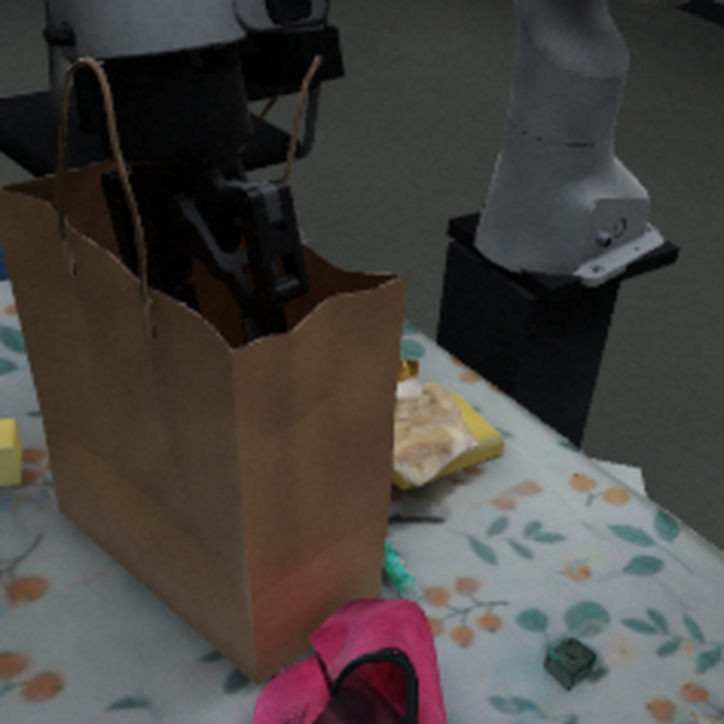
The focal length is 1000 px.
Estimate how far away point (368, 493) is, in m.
0.61
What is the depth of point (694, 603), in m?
0.72
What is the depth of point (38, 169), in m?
1.66
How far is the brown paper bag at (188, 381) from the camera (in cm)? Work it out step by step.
Real size ≈ 27.2 cm
Opposite edges: (3, 253), (387, 520)
Size in pixels = √((387 − 3)² + (520 − 253)²) = 468 px
Distance = focal length × real size ÷ size in pixels = 1000 × 27.2 ÷ 468 = 58.1 cm
